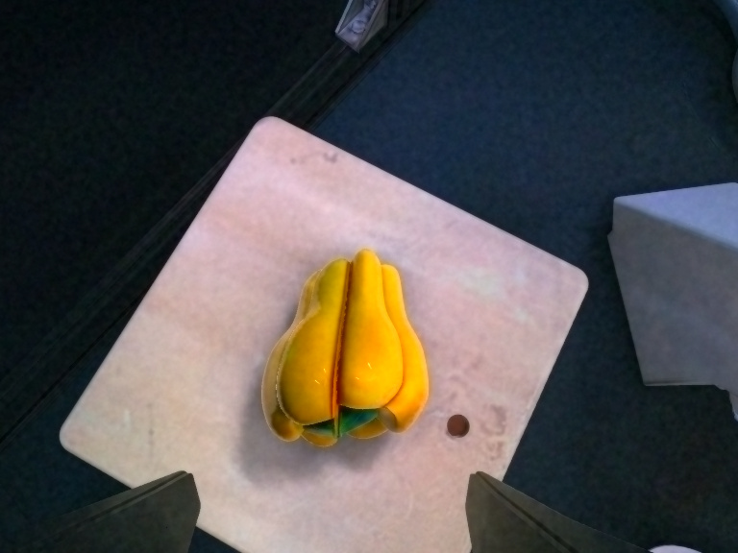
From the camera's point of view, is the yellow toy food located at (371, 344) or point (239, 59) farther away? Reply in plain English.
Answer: Point (239, 59).
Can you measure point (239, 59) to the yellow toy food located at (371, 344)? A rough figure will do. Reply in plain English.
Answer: Best guess: 19 centimeters.
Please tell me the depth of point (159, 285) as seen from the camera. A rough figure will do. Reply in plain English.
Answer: Point (159, 285) sits about 20 centimeters away.
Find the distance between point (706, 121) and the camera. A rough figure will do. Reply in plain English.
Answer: About 34 centimeters from the camera.
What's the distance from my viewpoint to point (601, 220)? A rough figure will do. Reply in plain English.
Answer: It's 33 centimeters away.
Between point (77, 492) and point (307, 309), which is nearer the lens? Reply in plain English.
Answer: That would be point (307, 309).
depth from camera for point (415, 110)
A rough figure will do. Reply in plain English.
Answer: Looks like 34 centimeters.
